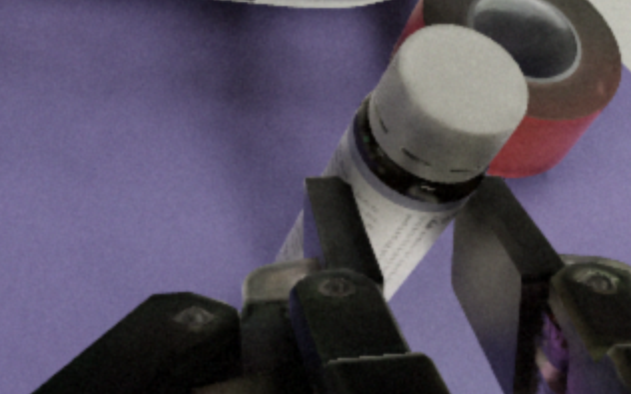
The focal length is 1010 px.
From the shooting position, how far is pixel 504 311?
14.9 cm

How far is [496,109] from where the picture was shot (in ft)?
0.494

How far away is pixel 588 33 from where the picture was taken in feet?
0.825

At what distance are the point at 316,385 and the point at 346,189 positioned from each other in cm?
5.8

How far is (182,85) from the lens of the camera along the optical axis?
0.241 meters

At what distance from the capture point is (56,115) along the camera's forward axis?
0.743ft

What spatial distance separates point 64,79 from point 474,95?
116mm

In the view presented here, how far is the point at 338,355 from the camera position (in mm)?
115

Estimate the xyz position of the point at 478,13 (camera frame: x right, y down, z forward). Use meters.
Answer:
(0.041, -0.046, 0.254)

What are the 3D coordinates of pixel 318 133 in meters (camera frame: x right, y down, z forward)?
(0.001, -0.016, 0.245)

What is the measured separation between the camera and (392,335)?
0.392 ft

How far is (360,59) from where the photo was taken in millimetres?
261

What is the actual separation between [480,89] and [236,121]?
0.321 feet
